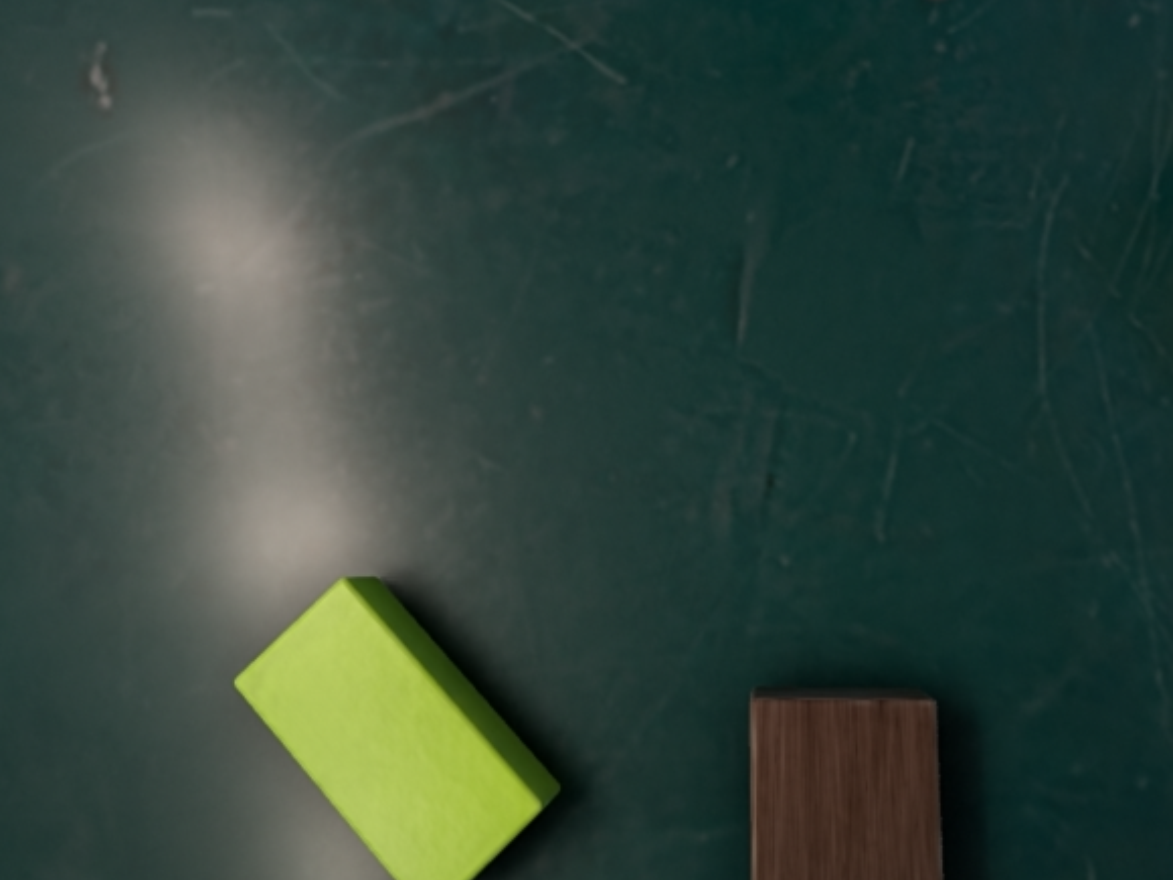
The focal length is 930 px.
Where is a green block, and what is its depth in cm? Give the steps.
Position in the image: (387, 749)
Endpoints: (293, 623), (497, 855)
Span in the image = √((497 - 293)² + (855 - 623)²) = 309 px
Physical span ≈ 4.9 cm
Depth = focal length · physical span / span in the image = 930 · 4.9 / 309 = 14.7 cm
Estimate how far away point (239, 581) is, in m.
0.165
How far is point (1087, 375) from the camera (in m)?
0.161
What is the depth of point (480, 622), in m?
0.161
